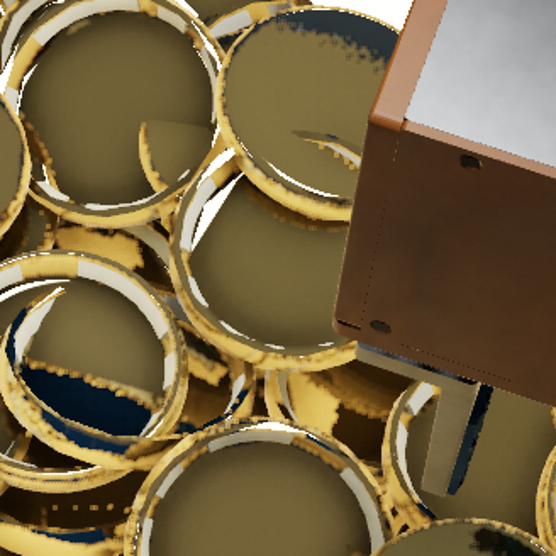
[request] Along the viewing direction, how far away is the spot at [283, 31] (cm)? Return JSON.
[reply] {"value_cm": 72.7}
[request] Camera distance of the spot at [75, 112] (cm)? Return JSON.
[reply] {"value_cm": 73.6}
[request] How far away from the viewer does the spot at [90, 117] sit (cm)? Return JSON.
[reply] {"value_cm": 73.5}
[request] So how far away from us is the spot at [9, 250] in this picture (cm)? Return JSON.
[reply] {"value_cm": 71.6}
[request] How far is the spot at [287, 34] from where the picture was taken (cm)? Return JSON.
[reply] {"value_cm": 72.7}
